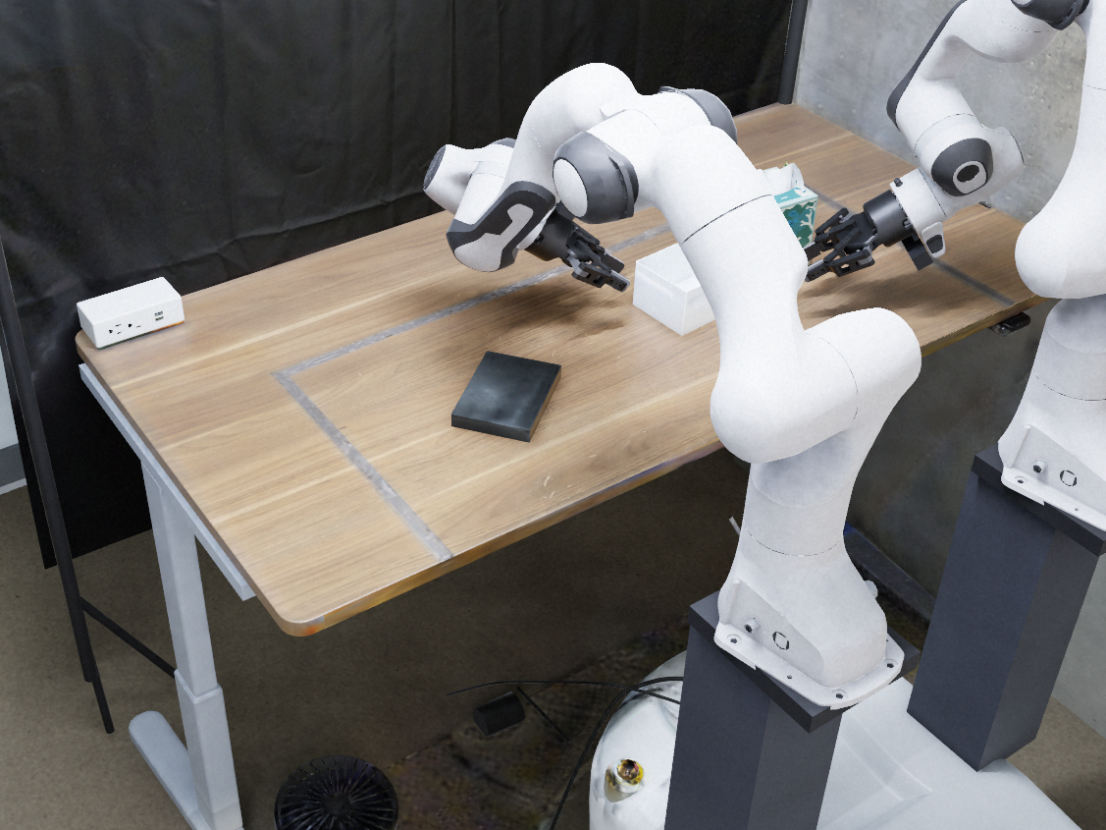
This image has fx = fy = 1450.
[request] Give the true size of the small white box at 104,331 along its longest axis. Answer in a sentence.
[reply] Measured end to end, the small white box at 104,331 is approximately 0.15 m.
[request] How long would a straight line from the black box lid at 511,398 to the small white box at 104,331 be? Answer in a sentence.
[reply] The segment joining the black box lid at 511,398 and the small white box at 104,331 has a length of 0.62 m.
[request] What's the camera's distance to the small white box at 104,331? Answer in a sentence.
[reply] The small white box at 104,331 appears at a camera distance of 2.16 m.
